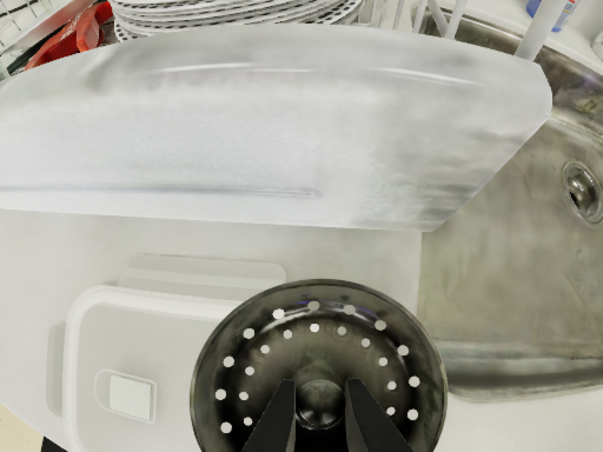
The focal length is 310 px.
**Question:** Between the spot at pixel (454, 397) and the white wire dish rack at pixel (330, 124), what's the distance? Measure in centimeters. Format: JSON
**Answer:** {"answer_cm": 17.4}

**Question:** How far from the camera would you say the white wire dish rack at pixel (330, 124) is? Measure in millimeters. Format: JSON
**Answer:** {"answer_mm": 75}

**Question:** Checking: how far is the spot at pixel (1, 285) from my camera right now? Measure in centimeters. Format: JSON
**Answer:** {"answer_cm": 17.7}

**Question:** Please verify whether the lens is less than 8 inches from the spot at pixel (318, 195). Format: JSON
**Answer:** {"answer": true}

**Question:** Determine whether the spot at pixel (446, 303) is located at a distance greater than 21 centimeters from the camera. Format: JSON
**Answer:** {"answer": true}

